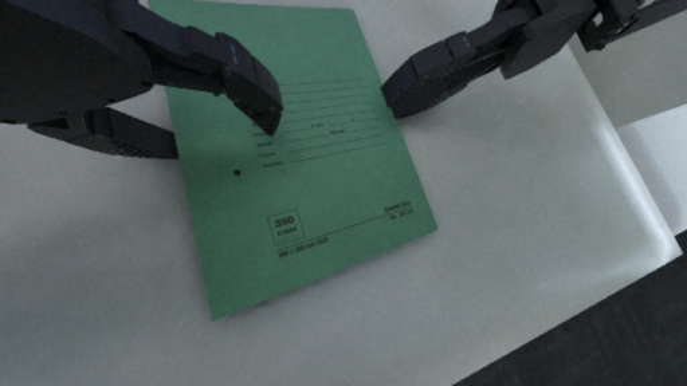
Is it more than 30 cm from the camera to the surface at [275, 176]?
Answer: no
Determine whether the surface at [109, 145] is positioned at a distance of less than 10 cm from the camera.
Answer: no
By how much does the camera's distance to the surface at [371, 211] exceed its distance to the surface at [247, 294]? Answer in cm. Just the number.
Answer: 5.7
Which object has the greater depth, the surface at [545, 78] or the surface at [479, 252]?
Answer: surface at [545, 78]
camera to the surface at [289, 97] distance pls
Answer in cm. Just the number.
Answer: 25.6
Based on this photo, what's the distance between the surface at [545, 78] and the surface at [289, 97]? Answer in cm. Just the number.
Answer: 47.1
